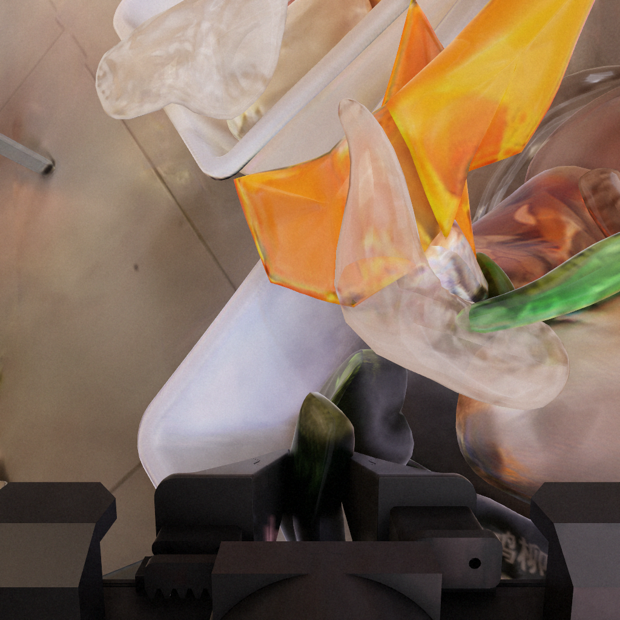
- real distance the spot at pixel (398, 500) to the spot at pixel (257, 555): 4.8 centimeters
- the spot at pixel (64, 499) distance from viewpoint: 11.2 centimeters
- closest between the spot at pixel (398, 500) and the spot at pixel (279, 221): the spot at pixel (398, 500)
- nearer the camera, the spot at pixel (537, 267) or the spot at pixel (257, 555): the spot at pixel (257, 555)
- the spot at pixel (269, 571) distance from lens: 9.0 centimeters
